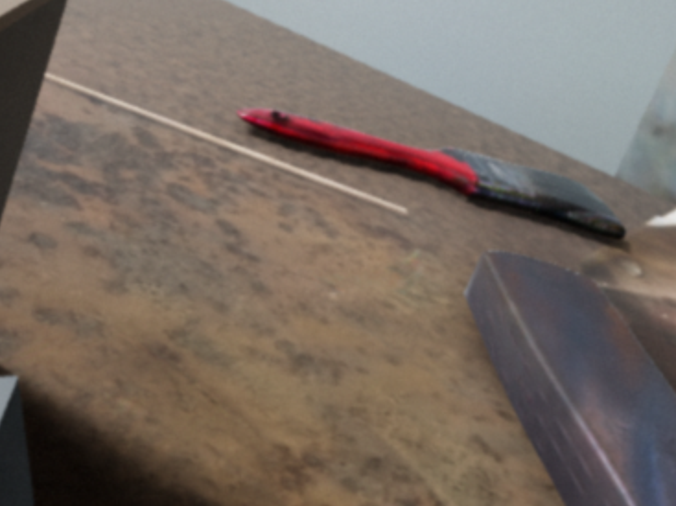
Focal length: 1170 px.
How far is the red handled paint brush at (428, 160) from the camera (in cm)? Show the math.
True size ≈ 21.6 cm
Opposite edges: (247, 108), (617, 216)
Size in pixels = sqrt((617 - 247)^2 + (216 - 108)^2) = 385 px
Depth = focal length * true size / size in pixels = 1170 * 21.6 / 385 = 65.6 cm
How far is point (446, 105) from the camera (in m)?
0.799
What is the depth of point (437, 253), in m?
0.542
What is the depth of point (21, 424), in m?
0.115
